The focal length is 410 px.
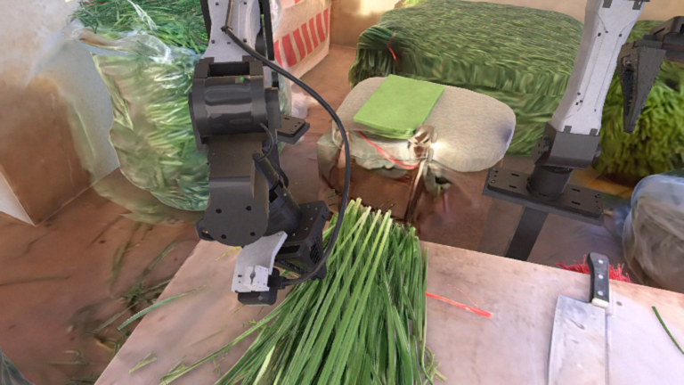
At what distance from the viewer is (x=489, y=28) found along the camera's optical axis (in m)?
1.450

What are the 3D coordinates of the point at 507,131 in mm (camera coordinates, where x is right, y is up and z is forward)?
(392, 145, 984)

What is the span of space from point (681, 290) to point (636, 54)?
794mm

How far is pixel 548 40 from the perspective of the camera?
1387 millimetres

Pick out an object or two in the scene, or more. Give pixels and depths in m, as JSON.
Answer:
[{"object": "cleaver", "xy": [565, 353], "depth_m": 0.540}, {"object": "yellow-green stalk", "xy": [264, 355], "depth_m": 0.441}]

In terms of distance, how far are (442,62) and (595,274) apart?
896 mm

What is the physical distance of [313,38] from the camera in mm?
1843

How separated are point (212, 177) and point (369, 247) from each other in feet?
1.049

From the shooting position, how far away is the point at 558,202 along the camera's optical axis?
75.1 cm

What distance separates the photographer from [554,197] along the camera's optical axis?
75.0 cm

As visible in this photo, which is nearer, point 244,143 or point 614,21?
point 244,143

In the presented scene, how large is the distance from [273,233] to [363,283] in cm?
15.8

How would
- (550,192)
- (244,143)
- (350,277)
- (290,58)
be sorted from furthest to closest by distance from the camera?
1. (290,58)
2. (550,192)
3. (350,277)
4. (244,143)

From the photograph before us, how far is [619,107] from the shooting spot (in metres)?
1.287

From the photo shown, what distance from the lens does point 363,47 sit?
1421mm

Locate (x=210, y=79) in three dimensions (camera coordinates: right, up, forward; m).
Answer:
(-0.126, 0.108, 0.399)

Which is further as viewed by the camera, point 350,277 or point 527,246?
point 527,246

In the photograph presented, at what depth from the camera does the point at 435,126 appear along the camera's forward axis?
0.979 m
